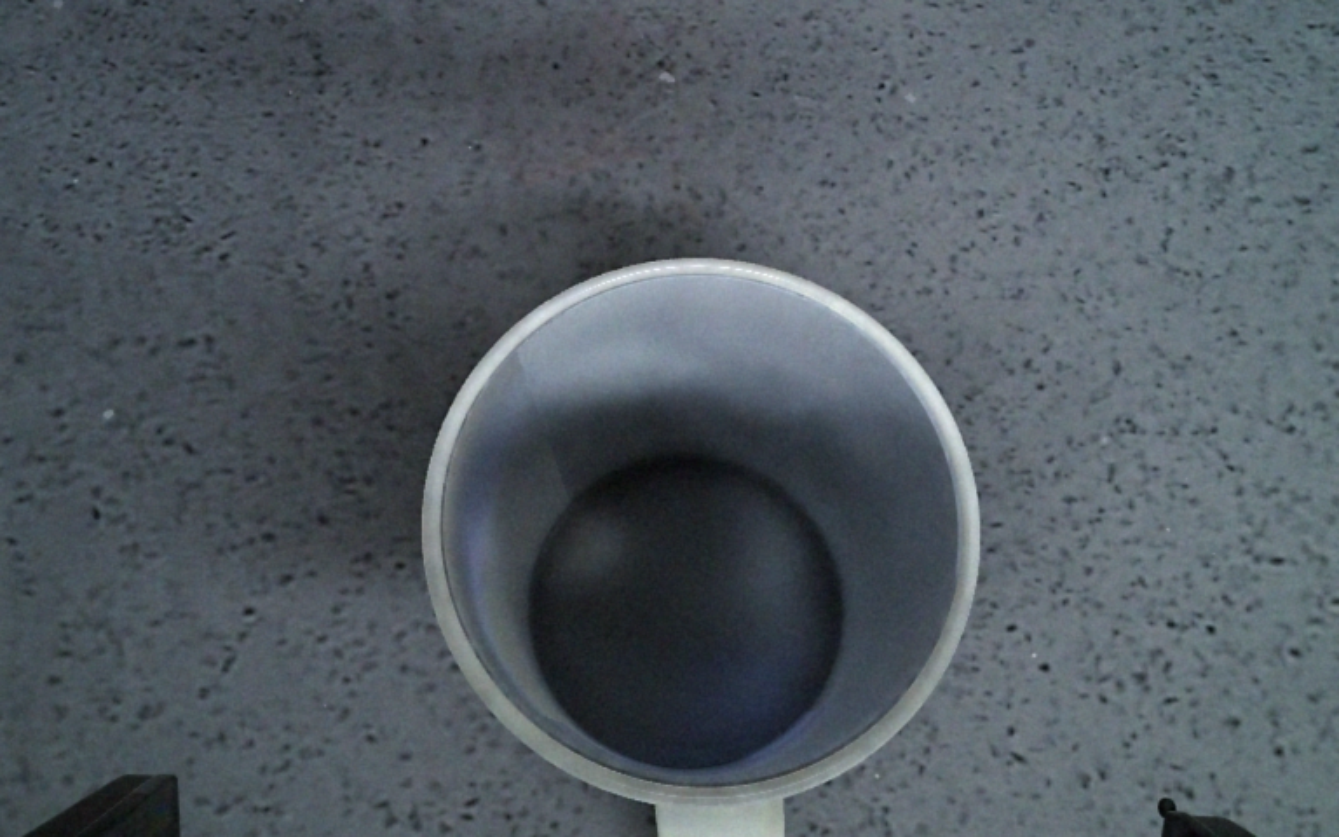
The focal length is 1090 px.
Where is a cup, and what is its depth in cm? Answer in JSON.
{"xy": [621, 494], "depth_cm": 25.5}
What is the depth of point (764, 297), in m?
0.175
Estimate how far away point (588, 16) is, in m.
0.302
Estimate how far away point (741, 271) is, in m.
0.171
